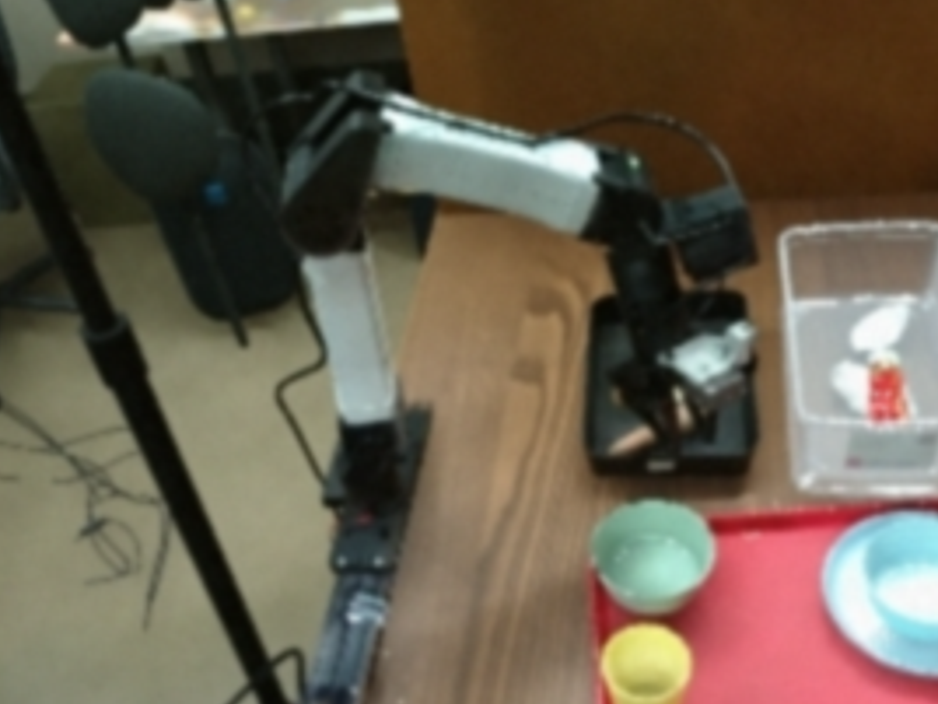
Q1. In this image, is the mint green bowl at (x=642, y=558) narrower than 200 millimetres?
A1. yep

